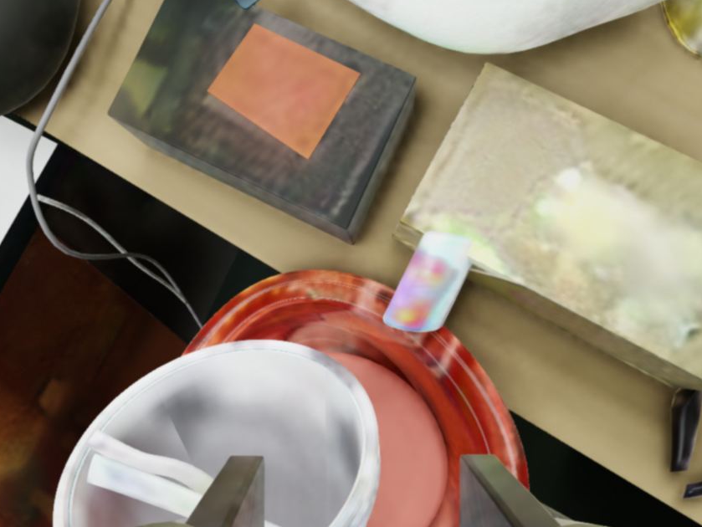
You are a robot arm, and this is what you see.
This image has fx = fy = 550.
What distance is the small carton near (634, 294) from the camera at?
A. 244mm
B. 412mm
A. 244mm
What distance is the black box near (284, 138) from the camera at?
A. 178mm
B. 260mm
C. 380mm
B. 260mm
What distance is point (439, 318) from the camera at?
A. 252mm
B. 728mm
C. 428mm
A. 252mm
